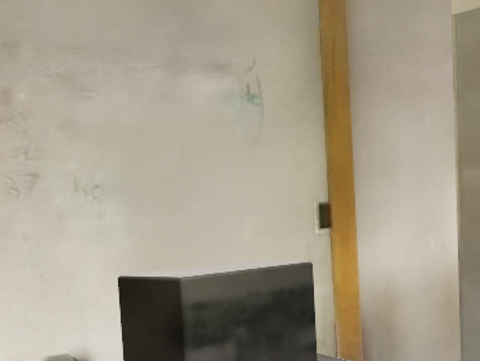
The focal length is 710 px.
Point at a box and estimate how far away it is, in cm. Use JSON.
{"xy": [203, 344], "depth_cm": 69.0}
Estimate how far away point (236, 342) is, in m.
0.72
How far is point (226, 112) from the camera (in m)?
1.27
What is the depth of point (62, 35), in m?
1.20
